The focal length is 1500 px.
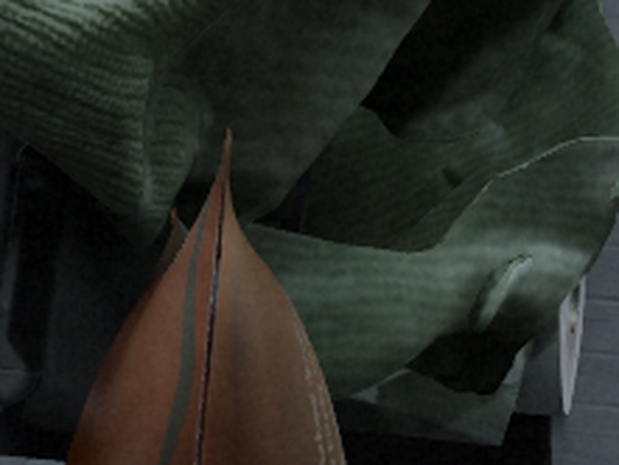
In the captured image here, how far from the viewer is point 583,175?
41.7 centimetres

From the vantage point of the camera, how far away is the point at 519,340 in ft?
1.388

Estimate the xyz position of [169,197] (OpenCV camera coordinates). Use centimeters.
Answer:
(-3.2, -0.8, 34.8)

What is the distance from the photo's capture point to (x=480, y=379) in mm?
439

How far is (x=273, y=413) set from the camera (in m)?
0.130

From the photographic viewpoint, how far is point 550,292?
414mm

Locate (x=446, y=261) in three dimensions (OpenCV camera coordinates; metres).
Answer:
(0.036, 0.008, 0.405)

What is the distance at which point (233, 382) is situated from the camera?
0.121 m

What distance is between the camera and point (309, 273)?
39.7cm

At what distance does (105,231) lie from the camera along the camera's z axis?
1.164 feet

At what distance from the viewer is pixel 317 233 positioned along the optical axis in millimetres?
519

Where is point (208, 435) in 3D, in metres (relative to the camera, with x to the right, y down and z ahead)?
(-0.008, 0.016, 0.117)
